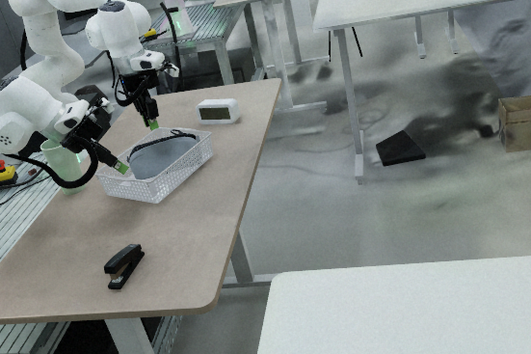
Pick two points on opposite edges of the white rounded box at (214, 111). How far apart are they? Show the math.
Actual size: about 14.8 cm
Opposite edges: (195, 111), (239, 111)
Apparent size = 239 - 195 = 44 px
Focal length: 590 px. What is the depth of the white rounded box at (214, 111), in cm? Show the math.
Distance from the camera = focal length * actual size / apparent size = 590 * 14.8 / 44 = 198.5 cm
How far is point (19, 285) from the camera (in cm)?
136.6
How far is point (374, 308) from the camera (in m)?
1.055
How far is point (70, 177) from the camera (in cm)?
168.4
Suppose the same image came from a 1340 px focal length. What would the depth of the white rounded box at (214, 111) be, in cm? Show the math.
Distance from the camera = focal length * actual size / apparent size = 1340 * 14.8 / 44 = 450.7 cm
